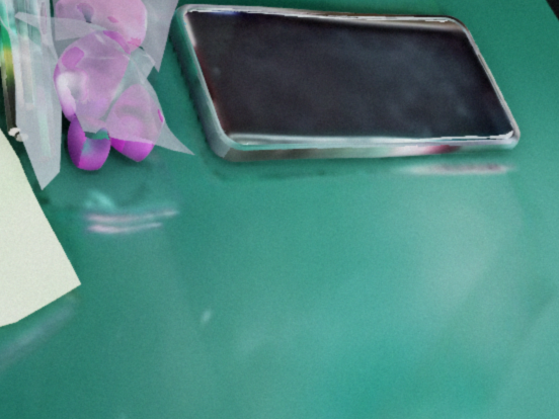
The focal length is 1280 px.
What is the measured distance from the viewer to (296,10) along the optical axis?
0.593m

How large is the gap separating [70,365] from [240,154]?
4.82 inches

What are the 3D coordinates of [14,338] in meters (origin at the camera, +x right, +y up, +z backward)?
(-0.092, -0.045, -0.453)

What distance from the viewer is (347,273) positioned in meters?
0.531

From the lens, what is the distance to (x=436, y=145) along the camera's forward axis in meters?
0.584

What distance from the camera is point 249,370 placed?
19.11 inches

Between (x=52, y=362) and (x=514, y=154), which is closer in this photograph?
(x=52, y=362)

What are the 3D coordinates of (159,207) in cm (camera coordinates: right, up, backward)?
(-4.7, 0.1, -51.0)

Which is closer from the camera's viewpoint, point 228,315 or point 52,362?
point 52,362

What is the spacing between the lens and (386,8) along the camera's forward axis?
2.095 ft

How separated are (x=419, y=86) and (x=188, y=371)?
200 millimetres

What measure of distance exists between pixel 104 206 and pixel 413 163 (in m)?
0.156

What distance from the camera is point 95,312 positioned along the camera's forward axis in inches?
18.58

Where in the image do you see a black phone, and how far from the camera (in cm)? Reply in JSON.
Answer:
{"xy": [276, 83], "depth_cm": 56.1}

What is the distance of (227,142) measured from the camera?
1.736ft

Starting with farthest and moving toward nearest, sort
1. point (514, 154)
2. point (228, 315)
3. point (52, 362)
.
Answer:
point (514, 154) > point (228, 315) > point (52, 362)

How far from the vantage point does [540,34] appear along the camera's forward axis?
0.680 m

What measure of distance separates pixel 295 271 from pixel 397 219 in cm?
6.4
